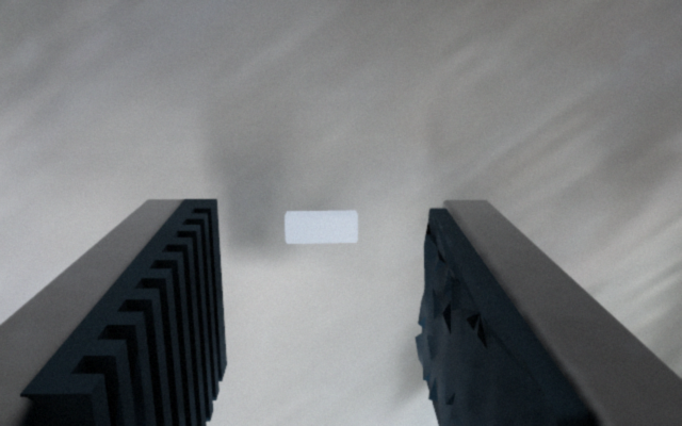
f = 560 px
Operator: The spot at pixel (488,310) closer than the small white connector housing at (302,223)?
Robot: yes
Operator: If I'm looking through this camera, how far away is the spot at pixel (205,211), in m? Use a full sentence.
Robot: The distance between the lens and the spot at pixel (205,211) is 0.067 m.
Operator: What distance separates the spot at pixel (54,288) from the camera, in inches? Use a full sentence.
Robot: The spot at pixel (54,288) appears at a camera distance of 1.8 in.
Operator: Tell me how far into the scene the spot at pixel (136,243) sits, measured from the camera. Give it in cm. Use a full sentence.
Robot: The camera sees the spot at pixel (136,243) at a depth of 5.6 cm.
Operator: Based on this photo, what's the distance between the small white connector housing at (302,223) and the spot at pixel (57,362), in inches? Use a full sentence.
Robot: The vector from the small white connector housing at (302,223) to the spot at pixel (57,362) has a length of 2.3 in.
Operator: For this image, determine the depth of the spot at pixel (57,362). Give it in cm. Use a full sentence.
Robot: Seen from the camera, the spot at pixel (57,362) lies at a depth of 3.5 cm.
